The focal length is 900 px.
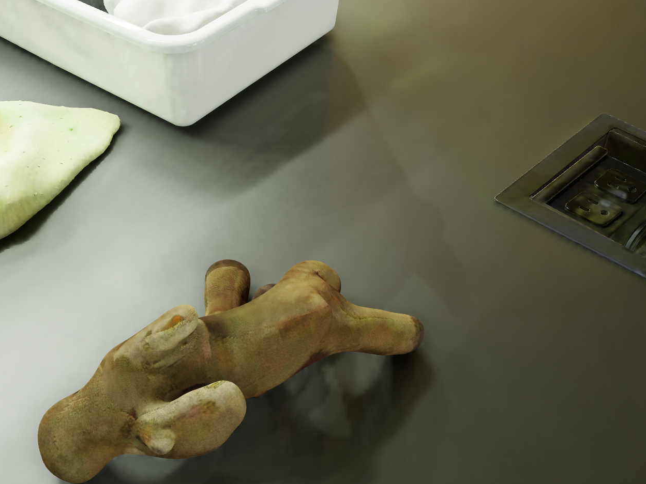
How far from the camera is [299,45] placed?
0.853 metres

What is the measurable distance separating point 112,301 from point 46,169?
0.465 ft

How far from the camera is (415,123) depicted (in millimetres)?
797

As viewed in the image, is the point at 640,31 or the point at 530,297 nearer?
the point at 530,297

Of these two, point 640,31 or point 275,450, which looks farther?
point 640,31

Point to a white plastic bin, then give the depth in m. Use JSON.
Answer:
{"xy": [149, 76], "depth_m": 0.744}

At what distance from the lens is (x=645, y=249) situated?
0.725 metres

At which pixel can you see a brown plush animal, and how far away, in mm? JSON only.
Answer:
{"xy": [125, 405], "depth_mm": 498}

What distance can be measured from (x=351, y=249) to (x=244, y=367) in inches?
7.09

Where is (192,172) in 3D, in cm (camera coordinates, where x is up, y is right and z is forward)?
(5.7, -10.7, 74.0)

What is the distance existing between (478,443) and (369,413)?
7.0cm

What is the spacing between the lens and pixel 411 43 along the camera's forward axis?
89.3cm

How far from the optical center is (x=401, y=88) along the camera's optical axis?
83.6cm

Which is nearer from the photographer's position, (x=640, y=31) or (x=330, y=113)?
(x=330, y=113)

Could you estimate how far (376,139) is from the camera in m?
0.779

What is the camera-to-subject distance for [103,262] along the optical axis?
663 mm

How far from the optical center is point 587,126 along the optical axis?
79.6 centimetres

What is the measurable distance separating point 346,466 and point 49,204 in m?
0.326

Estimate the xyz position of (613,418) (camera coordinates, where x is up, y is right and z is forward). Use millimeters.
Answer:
(-112, 184, 573)
